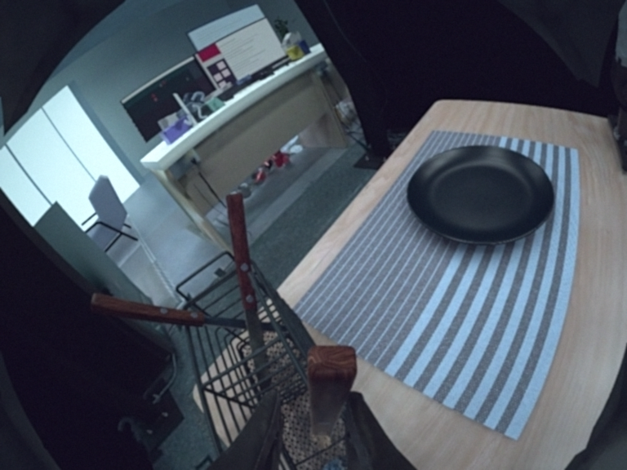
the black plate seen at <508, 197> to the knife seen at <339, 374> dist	35.8 cm
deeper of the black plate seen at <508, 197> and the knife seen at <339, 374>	The black plate
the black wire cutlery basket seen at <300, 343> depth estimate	16.8 cm
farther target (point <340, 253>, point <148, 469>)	Point <148, 469>
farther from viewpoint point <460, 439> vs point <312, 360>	Point <460, 439>
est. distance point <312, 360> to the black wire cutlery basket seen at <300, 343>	10.0 cm
